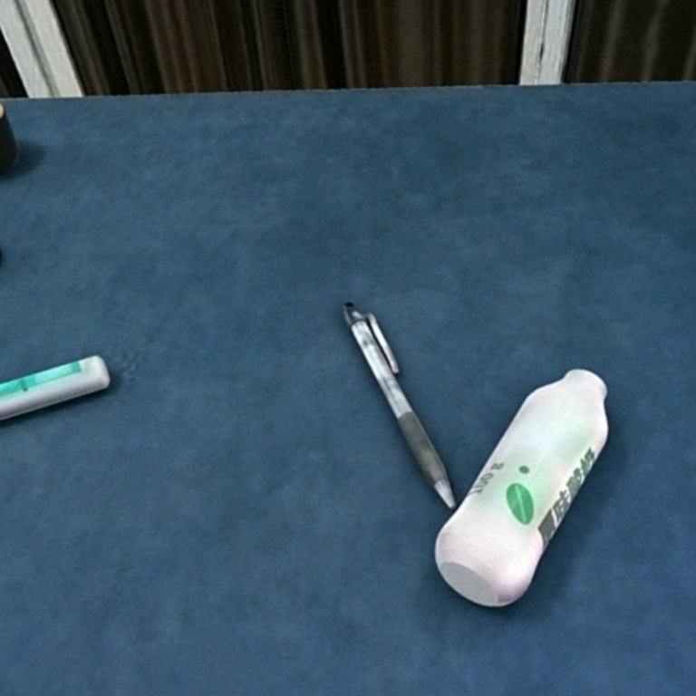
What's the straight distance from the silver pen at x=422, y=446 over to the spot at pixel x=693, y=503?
The distance of the silver pen at x=422, y=446 from the spot at pixel x=693, y=503 is about 12.4 cm.
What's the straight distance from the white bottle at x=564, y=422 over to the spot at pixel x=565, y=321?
The distance of the white bottle at x=564, y=422 from the spot at pixel x=565, y=321 is about 11.1 cm.
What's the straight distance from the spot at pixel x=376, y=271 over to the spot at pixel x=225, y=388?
The distance of the spot at pixel x=376, y=271 from the spot at pixel x=225, y=388 is about 12.3 cm.
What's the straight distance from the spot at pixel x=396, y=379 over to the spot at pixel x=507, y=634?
The distance of the spot at pixel x=396, y=379 from the spot at pixel x=507, y=634 is about 14.4 cm.
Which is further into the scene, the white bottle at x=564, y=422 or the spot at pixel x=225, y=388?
Between the white bottle at x=564, y=422 and the spot at pixel x=225, y=388, the greater distance from the camera belongs to the spot at pixel x=225, y=388.
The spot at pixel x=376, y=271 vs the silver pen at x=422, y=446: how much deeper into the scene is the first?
The spot at pixel x=376, y=271 is more remote from the camera than the silver pen at x=422, y=446 by 10.3 cm.
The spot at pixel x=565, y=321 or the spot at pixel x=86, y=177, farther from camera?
Of the spot at pixel x=565, y=321 and the spot at pixel x=86, y=177, the more remote from the camera is the spot at pixel x=86, y=177.
